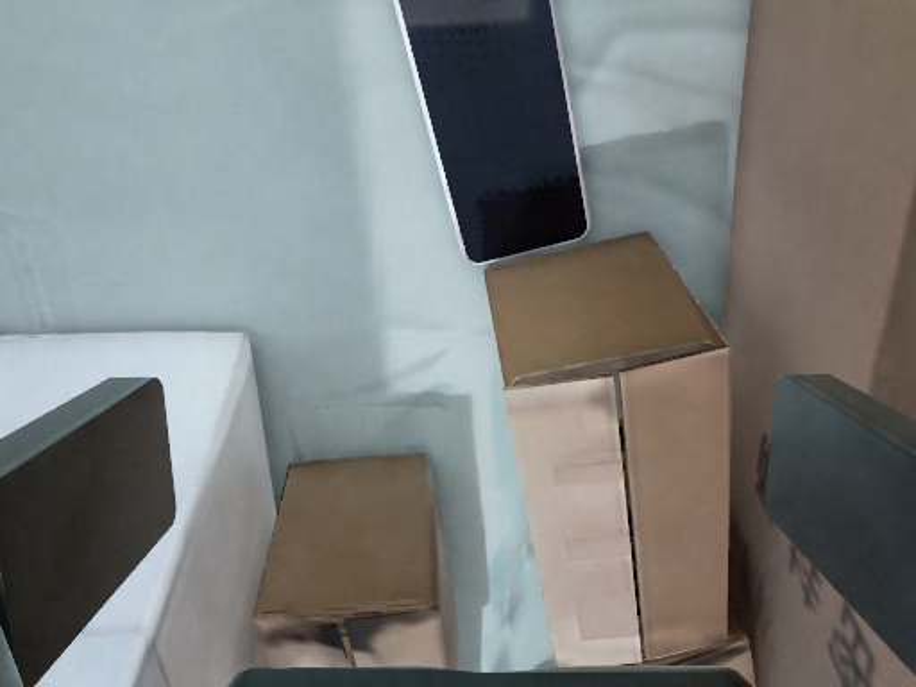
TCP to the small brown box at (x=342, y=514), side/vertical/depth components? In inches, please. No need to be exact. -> Left 3 inches, then down 7 inches, then forward 13 inches.
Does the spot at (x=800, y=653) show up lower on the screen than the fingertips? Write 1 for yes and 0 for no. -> 1.
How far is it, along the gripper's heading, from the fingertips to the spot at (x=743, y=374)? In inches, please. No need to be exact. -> Roughly 13 inches.
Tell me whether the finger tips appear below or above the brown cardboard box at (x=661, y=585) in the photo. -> The finger tips appear above the brown cardboard box at (x=661, y=585) in the photo.
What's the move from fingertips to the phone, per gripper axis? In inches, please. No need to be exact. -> Right 1 inch, then up 3 inches, then forward 12 inches.
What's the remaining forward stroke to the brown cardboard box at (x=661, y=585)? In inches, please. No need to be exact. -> Roughly 10 inches.
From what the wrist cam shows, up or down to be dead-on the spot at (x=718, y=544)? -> Down.
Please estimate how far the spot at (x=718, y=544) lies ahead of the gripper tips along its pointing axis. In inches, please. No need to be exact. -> Roughly 10 inches.
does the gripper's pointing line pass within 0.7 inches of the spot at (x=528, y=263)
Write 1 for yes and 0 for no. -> 0
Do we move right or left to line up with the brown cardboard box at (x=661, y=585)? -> Right.
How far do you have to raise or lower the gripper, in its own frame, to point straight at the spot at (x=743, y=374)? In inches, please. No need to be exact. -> The up/down offset of the spot at (x=743, y=374) from the tool axis, in the gripper frame, is 3 inches down.
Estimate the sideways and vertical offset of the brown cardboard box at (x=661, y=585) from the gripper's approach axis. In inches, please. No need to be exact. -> In the gripper frame, pointing the fingers straight at the brown cardboard box at (x=661, y=585) calls for a shift of 4 inches to the right and 7 inches down.
